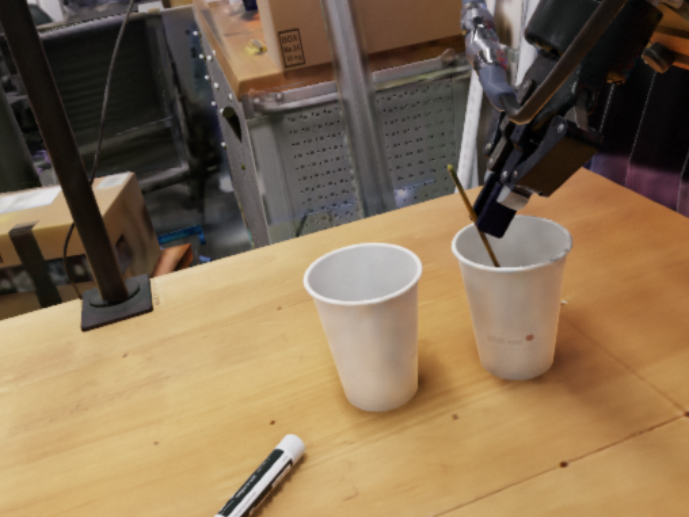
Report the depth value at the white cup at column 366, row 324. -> 478 mm
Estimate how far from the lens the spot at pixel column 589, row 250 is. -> 693 mm
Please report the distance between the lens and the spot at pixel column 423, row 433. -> 500 mm
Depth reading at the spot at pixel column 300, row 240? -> 818 mm
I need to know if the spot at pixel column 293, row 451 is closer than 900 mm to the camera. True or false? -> True
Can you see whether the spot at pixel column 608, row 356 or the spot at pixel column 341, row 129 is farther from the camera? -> The spot at pixel column 341, row 129
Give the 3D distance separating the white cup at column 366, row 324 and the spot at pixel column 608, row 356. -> 210 mm
